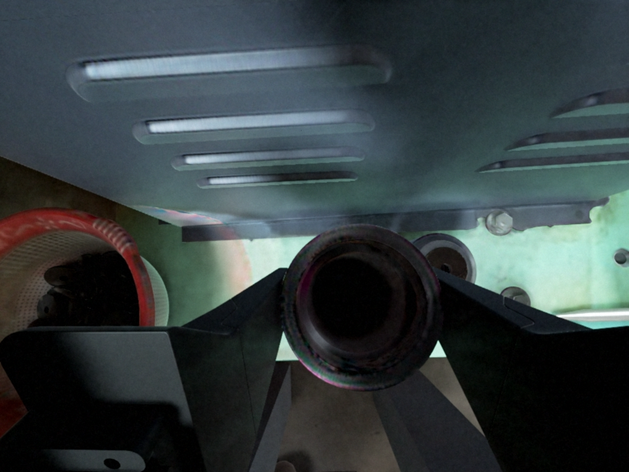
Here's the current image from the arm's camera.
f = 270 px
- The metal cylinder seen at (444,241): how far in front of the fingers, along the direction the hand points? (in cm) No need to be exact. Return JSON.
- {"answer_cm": 8}
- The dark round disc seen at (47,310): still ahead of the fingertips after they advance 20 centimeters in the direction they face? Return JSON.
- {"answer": false}
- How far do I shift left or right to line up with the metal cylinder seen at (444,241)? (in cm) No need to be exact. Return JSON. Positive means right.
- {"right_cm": 8}
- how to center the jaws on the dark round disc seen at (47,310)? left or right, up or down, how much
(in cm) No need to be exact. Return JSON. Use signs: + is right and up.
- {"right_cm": -29, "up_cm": -11}
